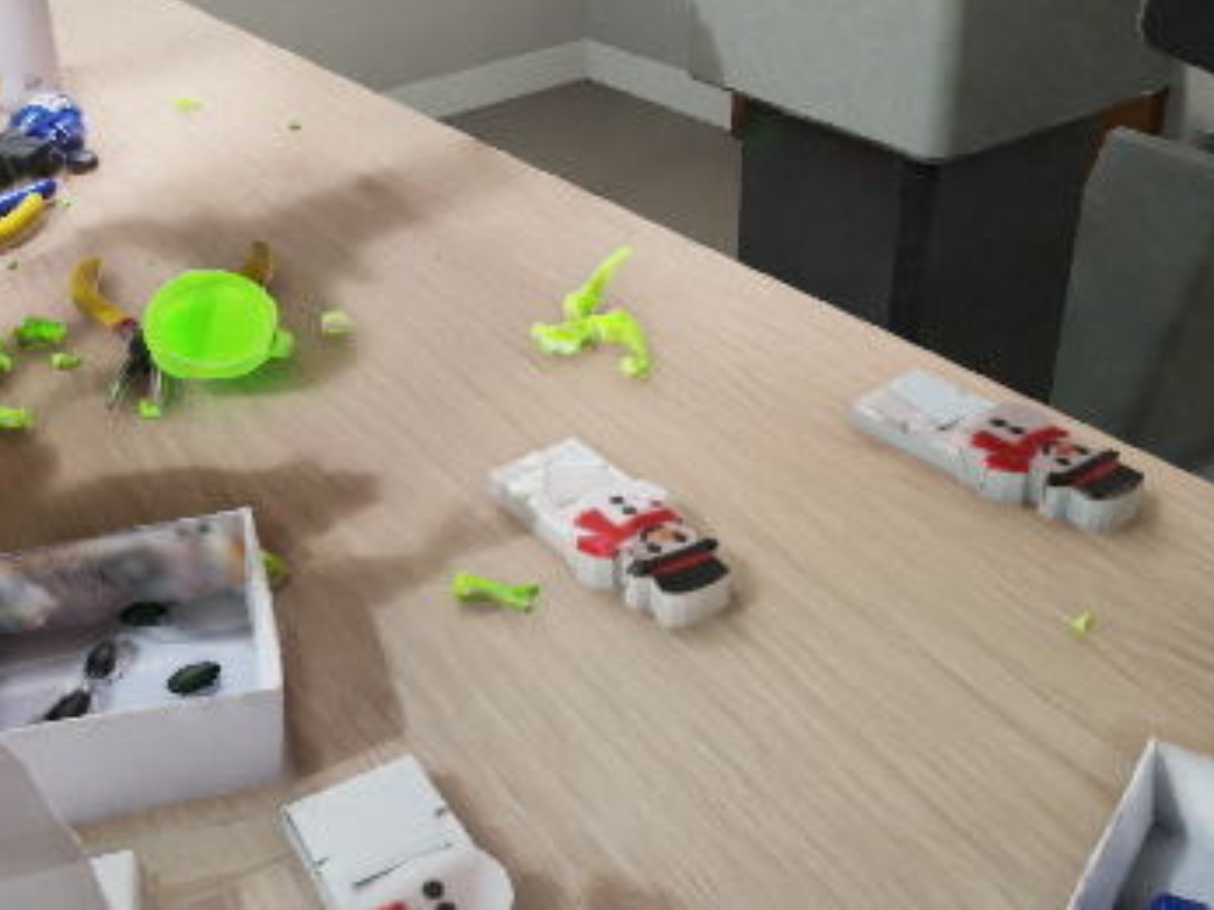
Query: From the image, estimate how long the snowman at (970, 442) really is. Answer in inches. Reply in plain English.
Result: 3.2 inches.
